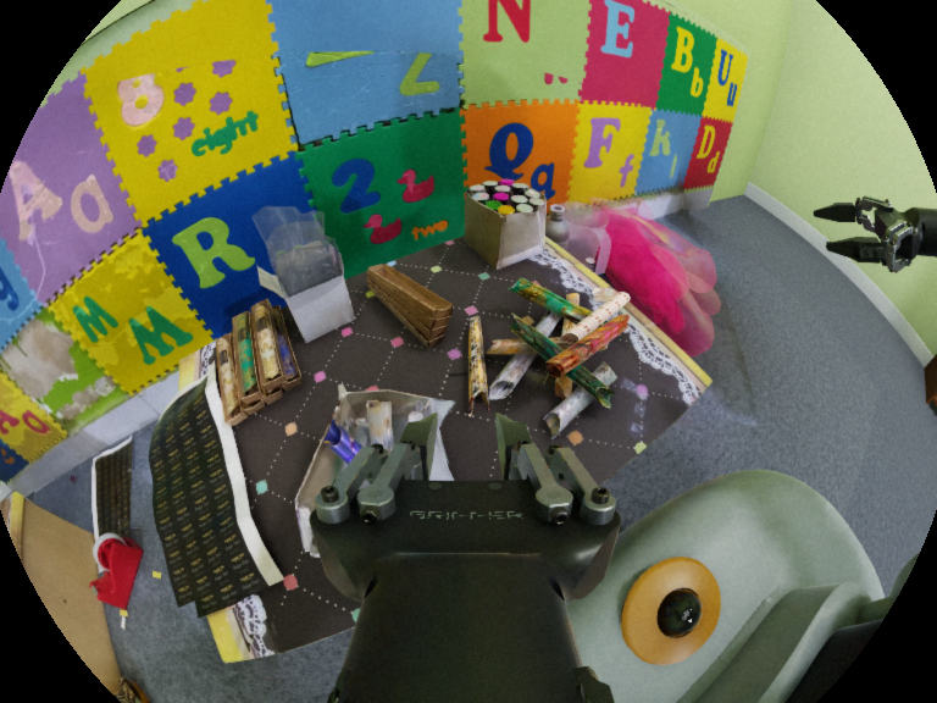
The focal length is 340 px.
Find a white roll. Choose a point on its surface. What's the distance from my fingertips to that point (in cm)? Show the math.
Where the fingertips would meet: pixel (466, 417), depth ≈ 20.3 cm
White roll: pixel (504, 387), depth ≈ 33.8 cm
Ahead = object depth − fingertip depth = 33.8 − 20.3 = 13.5 cm
Right of the fingertips ≈ 3.7 cm
Down from the fingertips ≈ -0.4 cm
Total distance = √(ahead² + right² + down²) = √(13.5² + 3.7² + (-0.4)²) = 14.0 cm
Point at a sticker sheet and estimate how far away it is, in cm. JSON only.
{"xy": [114, 460], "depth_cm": 49.9}
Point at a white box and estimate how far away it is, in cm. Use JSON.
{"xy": [311, 317], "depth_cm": 36.3}
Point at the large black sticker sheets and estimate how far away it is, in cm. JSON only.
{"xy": [188, 460], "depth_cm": 27.5}
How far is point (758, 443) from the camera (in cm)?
51.5
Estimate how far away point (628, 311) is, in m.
0.41
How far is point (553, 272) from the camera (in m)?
0.46
